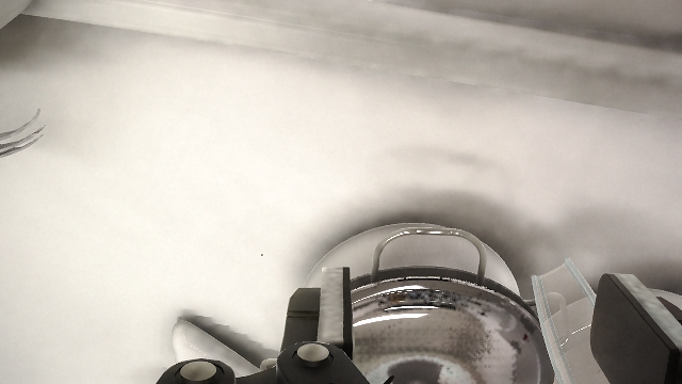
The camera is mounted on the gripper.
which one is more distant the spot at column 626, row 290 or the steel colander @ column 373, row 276 the steel colander @ column 373, row 276
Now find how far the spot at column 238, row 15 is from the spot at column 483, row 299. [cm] around 11.9 cm
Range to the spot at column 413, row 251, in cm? around 25.1 cm
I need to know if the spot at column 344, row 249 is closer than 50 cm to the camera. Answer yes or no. yes
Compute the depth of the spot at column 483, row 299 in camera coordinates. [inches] around 9.1 in
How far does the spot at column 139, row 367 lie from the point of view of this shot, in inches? around 12.5 in
